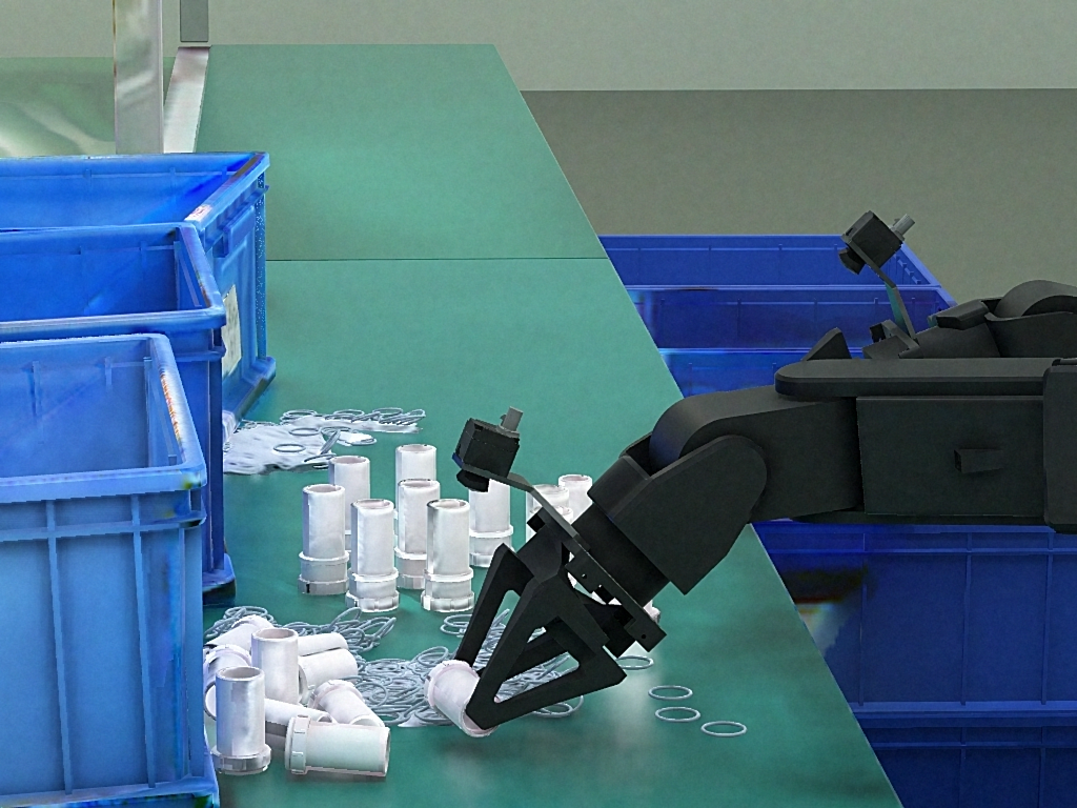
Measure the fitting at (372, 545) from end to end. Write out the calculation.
Actual span ≈ 6.8 cm
Endpoints: (372, 498), (372, 612)
Span in pixels = 612 - 498 = 114 px
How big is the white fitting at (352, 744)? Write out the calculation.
Actual span ≈ 5.6 cm
Endpoints: (285, 743), (390, 746)
Span in pixels = √((390 - 285)² + (746 - 743)²) = 105 px
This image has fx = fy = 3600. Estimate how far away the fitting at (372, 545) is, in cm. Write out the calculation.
Depth = focal length · actual span / span in pixels = 3600 · 6.8 / 114 = 214.7 cm
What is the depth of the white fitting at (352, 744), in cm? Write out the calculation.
Depth = focal length · actual span / span in pixels = 3600 · 5.6 / 105 = 192.0 cm
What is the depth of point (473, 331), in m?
2.974
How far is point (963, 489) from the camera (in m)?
1.812
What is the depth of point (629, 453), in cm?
187.6
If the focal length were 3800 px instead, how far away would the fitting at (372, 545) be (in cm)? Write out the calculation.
Depth = focal length · actual span / span in pixels = 3800 · 6.8 / 114 = 226.7 cm
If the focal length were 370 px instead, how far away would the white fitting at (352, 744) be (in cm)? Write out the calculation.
Depth = focal length · actual span / span in pixels = 370 · 5.6 / 105 = 19.7 cm
